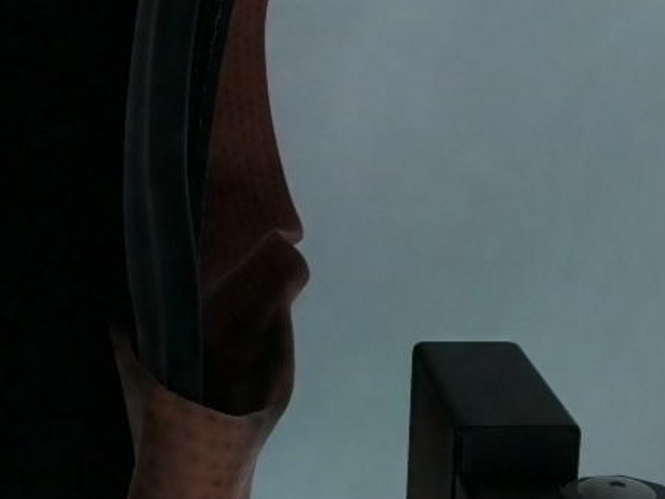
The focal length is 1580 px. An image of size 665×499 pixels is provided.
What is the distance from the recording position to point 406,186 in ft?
1.21

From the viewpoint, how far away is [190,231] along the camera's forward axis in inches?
5.26

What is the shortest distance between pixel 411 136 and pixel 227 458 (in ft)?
0.76

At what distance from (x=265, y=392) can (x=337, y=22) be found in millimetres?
192

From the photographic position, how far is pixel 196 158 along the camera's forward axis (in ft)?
0.50

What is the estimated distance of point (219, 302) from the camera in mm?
207

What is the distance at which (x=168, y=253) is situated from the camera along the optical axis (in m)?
0.13

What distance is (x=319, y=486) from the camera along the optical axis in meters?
0.39

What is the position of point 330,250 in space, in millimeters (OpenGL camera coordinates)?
(-1, 0, -365)

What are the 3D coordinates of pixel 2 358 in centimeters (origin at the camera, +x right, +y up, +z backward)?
(-3.0, -1.0, -14.1)

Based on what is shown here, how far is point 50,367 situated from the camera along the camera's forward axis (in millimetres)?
146

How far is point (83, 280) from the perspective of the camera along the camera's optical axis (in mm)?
149

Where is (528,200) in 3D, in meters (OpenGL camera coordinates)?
(0.047, 0.012, -0.390)

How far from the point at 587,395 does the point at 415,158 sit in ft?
0.31

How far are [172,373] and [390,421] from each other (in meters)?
0.26

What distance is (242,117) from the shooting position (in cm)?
24.3

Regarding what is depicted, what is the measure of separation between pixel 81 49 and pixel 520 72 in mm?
242
